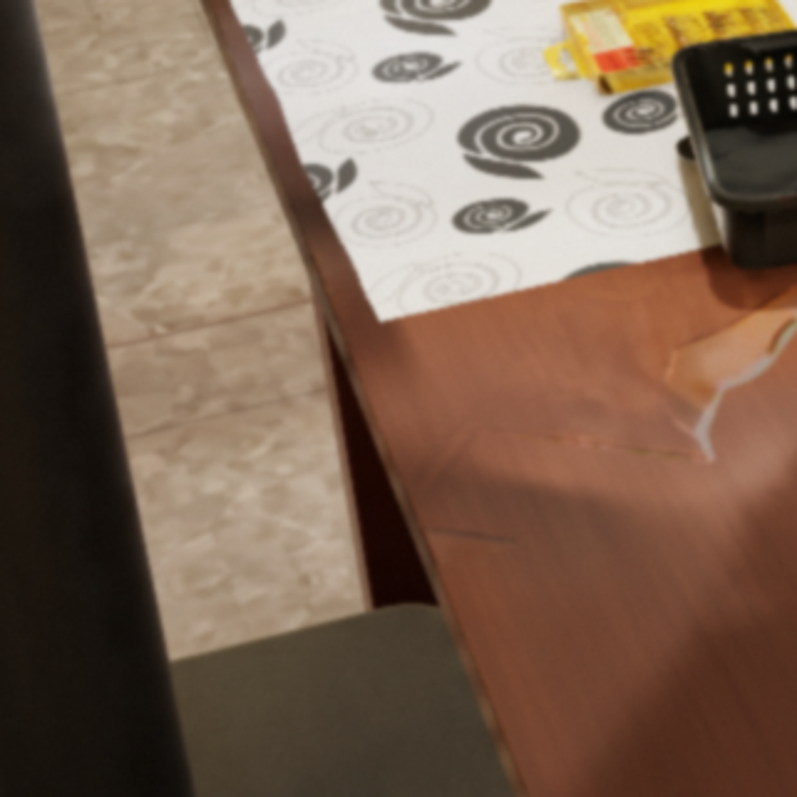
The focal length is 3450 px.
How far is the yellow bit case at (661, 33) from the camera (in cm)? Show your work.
Actual size: about 15.1 cm
Edges: (544, 57), (784, 9)
Apparent size = sqrt((784 - 544)^2 + (57 - 9)^2) = 245 px
Distance from the camera = focal length * actual size / apparent size = 3450 * 15.1 / 245 = 212.6 cm
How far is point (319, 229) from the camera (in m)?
1.955
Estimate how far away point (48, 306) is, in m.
1.973
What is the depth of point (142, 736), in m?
2.131
